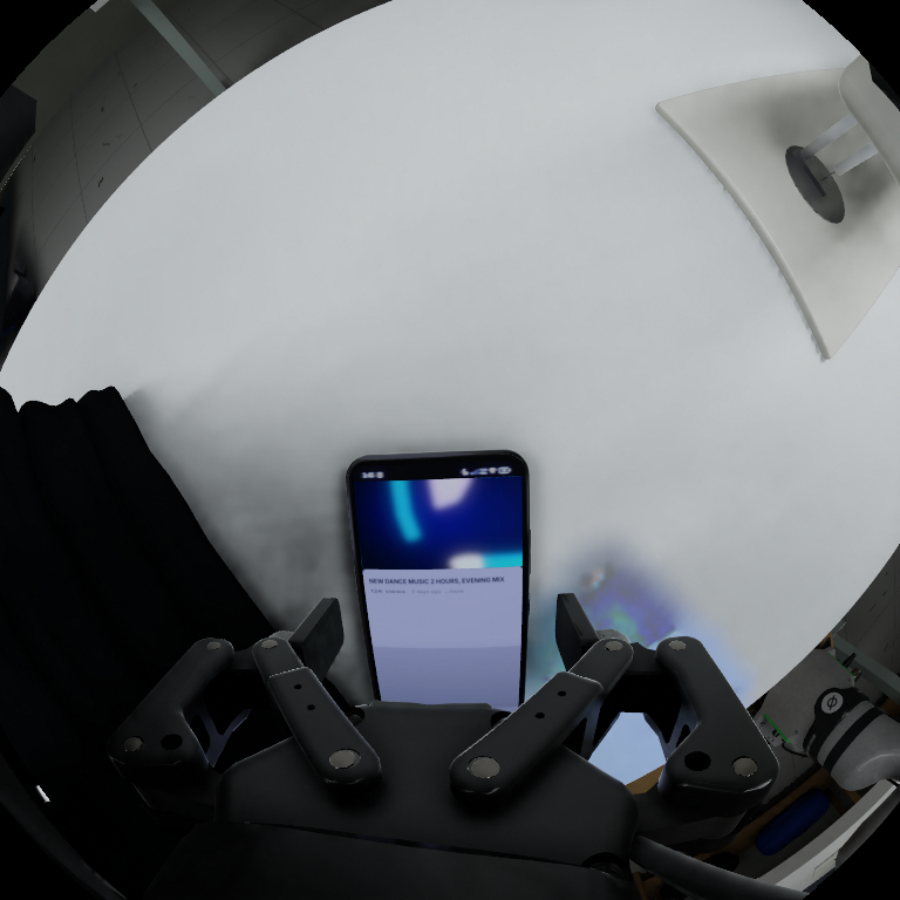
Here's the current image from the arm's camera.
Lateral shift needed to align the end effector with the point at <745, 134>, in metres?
Around 0.181 metres right.
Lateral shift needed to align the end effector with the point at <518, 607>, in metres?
Around 0.030 metres right.
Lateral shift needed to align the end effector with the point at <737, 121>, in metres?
Around 0.178 metres right.
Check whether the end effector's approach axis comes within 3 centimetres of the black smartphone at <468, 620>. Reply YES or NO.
YES
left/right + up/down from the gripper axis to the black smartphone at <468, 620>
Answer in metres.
The gripper should go 0.008 metres right and 0.011 metres down.
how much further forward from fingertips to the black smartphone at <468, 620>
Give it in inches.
Still 0.3 inches.
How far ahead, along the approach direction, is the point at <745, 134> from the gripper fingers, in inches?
0.4 inches forward.
